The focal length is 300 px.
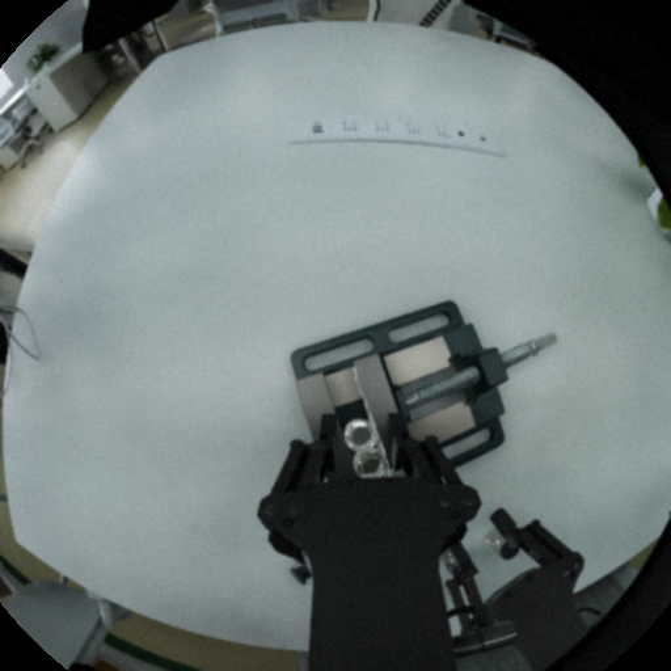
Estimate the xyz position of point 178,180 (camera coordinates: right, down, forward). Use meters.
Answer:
(-0.201, -0.200, 0.307)

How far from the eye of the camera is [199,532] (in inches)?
8.11

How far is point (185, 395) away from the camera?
0.239 metres

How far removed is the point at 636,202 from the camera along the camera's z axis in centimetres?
30.2

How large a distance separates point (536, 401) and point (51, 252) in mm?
660

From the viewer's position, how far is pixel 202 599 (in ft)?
0.608

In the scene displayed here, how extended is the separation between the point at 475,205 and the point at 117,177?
19.81 inches

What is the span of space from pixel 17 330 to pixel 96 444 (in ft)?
0.874

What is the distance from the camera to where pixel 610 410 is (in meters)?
0.221

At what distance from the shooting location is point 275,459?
22.4cm

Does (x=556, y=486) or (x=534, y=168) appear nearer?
(x=556, y=486)

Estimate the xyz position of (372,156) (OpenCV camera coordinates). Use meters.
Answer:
(0.044, -0.212, 0.305)

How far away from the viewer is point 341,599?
6.6 centimetres

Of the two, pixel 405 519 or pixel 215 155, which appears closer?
pixel 405 519

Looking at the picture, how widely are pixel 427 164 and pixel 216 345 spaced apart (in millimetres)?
308

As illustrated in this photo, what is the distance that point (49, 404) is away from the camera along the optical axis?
0.236 meters
